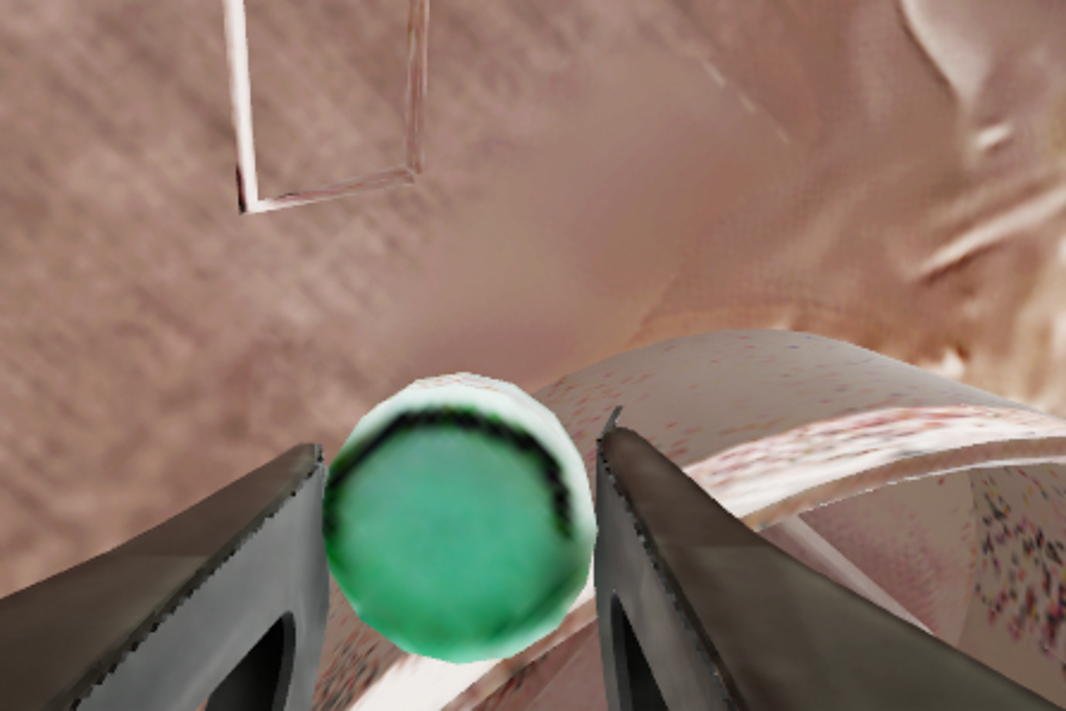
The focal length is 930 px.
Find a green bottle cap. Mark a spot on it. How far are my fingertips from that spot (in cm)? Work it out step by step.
Where the fingertips would meet: pixel (464, 482), depth ~ 10.2 cm
Green bottle cap: pixel (490, 542), depth ~ 9.4 cm
Forward = object depth - fingertip depth = 9.4 - 10.2 = -0.8 cm
Right of the fingertips ~ 0.3 cm
Down from the fingertips ~ 0.4 cm
Total distance = sqrt(forward**2 + right**2 + down**2) = sqrt((-0.8)**2 + 0.3**2 + 0.4**2) = 0.9 cm
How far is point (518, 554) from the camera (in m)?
0.094
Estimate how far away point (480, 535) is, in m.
0.094
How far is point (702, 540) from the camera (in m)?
0.065
